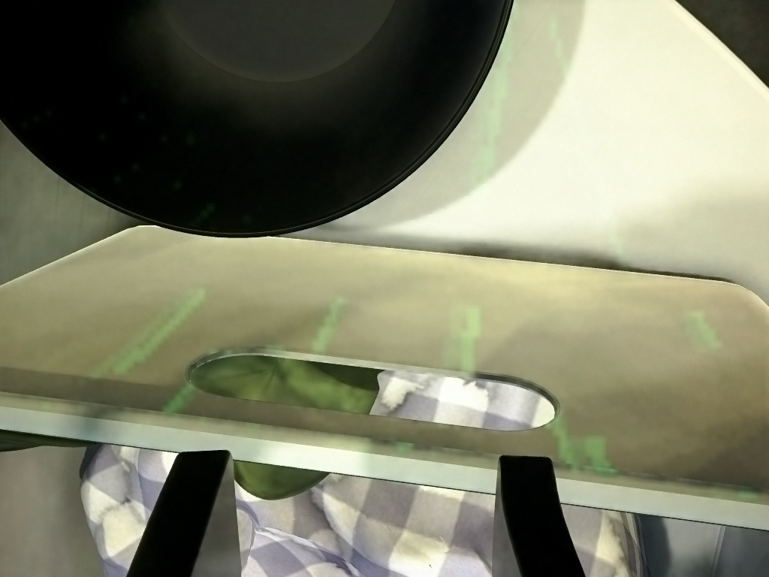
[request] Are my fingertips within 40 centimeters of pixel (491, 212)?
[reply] yes
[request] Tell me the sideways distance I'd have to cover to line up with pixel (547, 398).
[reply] 4.3 centimeters right, more or less.
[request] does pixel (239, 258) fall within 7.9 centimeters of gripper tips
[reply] no
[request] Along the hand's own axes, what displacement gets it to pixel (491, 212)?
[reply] You'd move 4.3 centimeters right, 2.8 centimeters down and 20.7 centimeters forward.
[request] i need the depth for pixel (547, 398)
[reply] It's 21.4 centimeters away.
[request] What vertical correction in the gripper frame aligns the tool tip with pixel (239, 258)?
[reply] Shift 3.7 centimeters down.
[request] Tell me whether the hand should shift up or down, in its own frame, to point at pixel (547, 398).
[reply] It's down in the gripper's frame.
